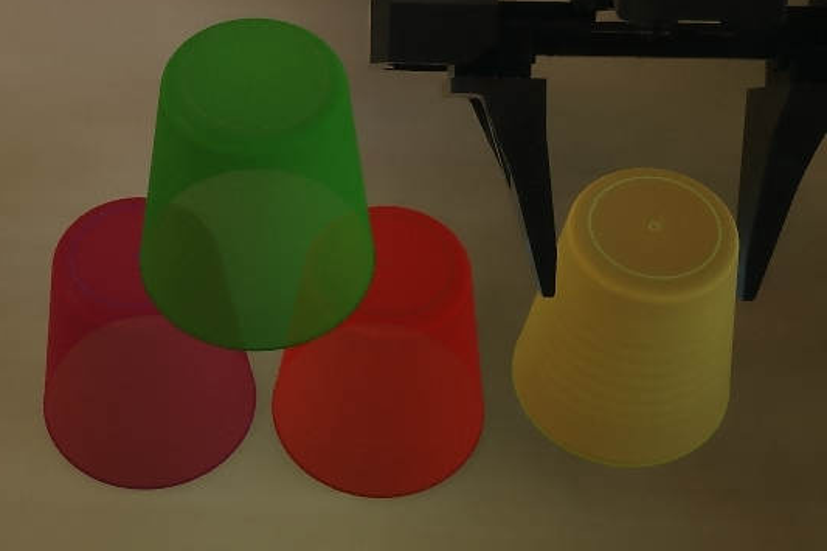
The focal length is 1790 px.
> The yellow plastic cup at pixel (640,247) from the red plastic cup at pixel (377,419), distance in centimetres? Return JSON.
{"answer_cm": 10.4}
> What gripper opening do I need for the green plastic cup at pixel (216,197) in centimetres? Return JSON.
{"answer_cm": 6.5}
> need width of the yellow plastic cup at pixel (640,247)
I need it in centimetres. Return JSON.
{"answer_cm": 6.7}
> From end to end, how long is the yellow plastic cup at pixel (640,247) in centimetres? Return JSON.
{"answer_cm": 10.3}
> What is the longest measurement of the green plastic cup at pixel (216,197) in centimetres? Return JSON.
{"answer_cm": 10.2}
> Estimate, in the real 3D scene, the distance from the green plastic cup at pixel (216,197) to the dark red plastic cup at pixel (154,404). I need it in centimetres. Return JSON.
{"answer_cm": 10.4}
